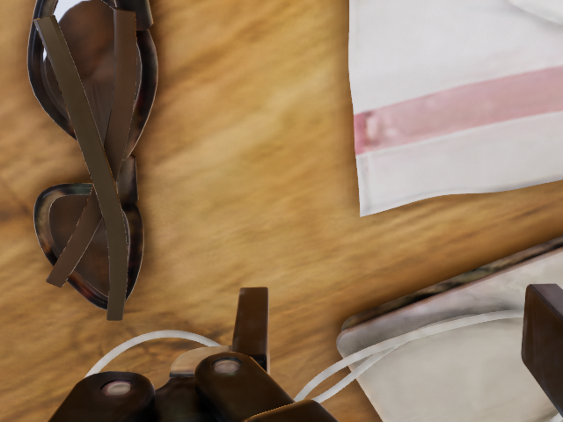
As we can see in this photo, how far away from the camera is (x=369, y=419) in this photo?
1.105 feet

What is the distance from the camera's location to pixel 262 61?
232 millimetres

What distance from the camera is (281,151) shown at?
0.827ft

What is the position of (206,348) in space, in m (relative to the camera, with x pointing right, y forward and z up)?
(-0.016, 0.136, -0.028)

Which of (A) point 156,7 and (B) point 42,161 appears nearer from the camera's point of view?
(A) point 156,7

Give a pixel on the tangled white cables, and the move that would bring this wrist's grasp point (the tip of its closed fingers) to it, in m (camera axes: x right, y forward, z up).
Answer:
(383,345), offset (0.013, 0.102, -0.030)

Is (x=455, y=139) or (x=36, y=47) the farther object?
(x=455, y=139)

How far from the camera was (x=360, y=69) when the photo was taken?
0.228m

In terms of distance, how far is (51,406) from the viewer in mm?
325

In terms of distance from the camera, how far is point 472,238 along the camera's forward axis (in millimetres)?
277

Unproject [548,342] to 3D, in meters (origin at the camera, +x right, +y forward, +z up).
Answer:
(0.061, 0.149, -0.030)

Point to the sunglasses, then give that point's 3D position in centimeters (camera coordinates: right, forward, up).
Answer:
[83,229], at (-7.5, 24.9, -0.7)

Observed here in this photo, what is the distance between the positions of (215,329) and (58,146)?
109 mm

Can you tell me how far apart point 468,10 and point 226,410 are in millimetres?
166

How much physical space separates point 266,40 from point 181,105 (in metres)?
0.039

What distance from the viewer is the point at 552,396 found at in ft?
0.486

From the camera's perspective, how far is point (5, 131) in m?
0.244

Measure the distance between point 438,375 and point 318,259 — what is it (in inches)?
3.17

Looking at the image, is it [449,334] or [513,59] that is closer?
[513,59]
